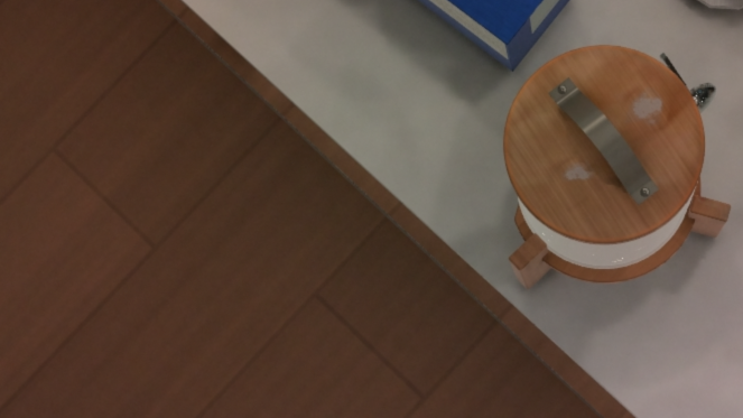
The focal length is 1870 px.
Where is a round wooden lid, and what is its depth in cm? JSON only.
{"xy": [614, 149], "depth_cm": 138.2}
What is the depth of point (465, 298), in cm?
246.1
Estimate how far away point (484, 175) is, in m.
1.736
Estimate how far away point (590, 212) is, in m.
1.402
